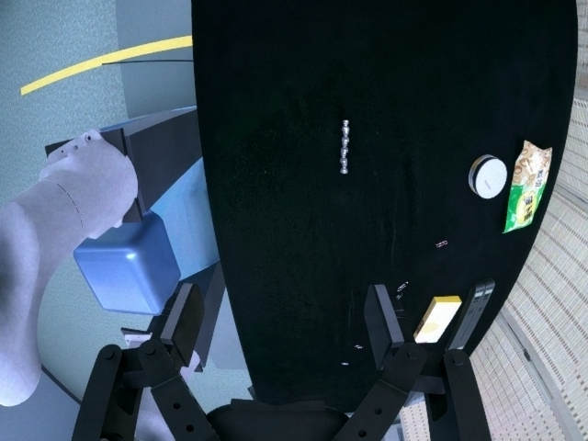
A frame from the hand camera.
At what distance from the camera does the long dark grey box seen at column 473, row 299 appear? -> ~0.530 m
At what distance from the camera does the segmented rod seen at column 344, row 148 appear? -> ~0.381 m
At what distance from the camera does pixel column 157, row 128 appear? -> ~0.469 m
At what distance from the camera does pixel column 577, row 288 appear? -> ~0.500 m
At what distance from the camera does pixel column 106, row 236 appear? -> ~0.510 m
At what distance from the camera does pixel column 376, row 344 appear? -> ~0.112 m
